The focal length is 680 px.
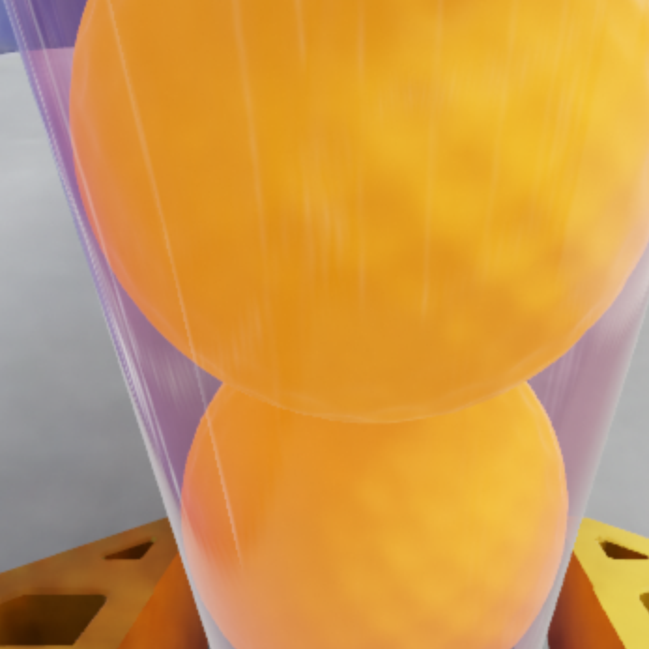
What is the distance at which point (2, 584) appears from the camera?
2.96 inches

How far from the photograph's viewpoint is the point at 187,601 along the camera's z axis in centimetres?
8.5

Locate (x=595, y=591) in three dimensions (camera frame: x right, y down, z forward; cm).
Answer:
(2.8, 2.7, 6.8)

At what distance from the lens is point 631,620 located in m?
0.062

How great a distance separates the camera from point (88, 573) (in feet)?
0.251

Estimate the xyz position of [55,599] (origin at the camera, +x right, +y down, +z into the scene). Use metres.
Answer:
(-0.027, 0.028, 0.074)

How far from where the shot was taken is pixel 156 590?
0.073 m

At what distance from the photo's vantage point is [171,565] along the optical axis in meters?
0.078

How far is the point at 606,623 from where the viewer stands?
6.3 centimetres

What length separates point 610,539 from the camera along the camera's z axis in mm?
80

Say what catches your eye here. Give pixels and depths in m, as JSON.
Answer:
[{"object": "clear plastic tube", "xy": [259, 88], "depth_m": 0.025}]
